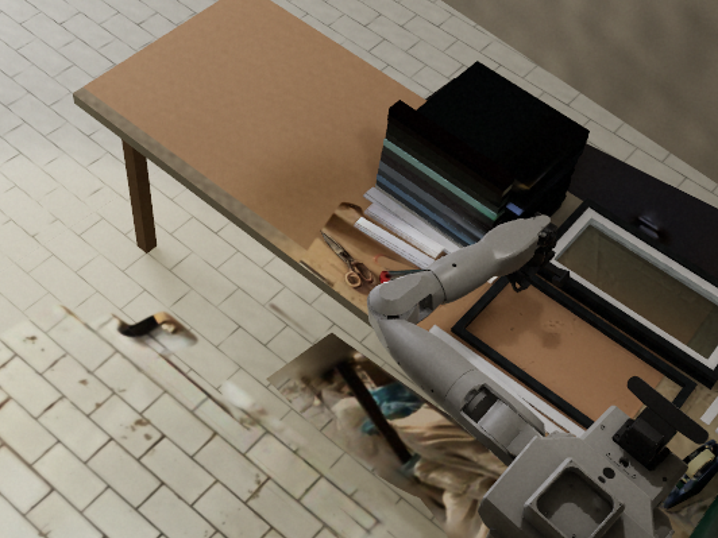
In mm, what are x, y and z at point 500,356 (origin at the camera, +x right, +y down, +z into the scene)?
(387, 241, 2864)

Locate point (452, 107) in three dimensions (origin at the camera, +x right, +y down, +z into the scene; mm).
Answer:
(272, -469, 3008)

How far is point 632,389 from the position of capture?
196.6cm

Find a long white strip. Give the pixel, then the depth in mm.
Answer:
[574,428], 2765 mm

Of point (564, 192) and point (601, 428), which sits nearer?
point (601, 428)

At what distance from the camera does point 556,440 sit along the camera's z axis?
1.91 meters

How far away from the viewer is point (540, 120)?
9.855 feet

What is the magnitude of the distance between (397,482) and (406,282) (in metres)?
1.23

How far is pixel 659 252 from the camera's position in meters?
3.10

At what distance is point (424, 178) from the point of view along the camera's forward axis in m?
3.02

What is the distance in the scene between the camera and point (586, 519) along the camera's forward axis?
181.3 centimetres

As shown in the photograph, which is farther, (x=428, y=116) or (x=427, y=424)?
(x=427, y=424)

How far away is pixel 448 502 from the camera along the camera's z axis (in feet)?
10.83

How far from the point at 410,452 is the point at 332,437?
0.27 m

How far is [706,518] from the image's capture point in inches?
102.27

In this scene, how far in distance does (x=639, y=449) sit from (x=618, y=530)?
20.2 centimetres

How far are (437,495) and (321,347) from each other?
1.998 feet

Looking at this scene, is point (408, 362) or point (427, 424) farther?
point (427, 424)
